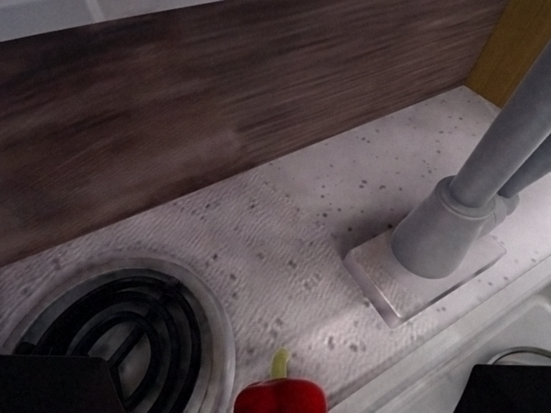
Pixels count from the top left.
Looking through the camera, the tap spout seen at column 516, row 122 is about 0.11 meters away.
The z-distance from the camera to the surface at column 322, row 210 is 0.24 meters.
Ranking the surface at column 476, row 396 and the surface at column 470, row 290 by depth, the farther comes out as the surface at column 470, row 290.
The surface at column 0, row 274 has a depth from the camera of 0.21 meters.
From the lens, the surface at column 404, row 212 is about 0.24 meters away.
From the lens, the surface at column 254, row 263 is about 0.22 meters away.
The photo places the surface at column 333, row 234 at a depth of 0.23 meters.
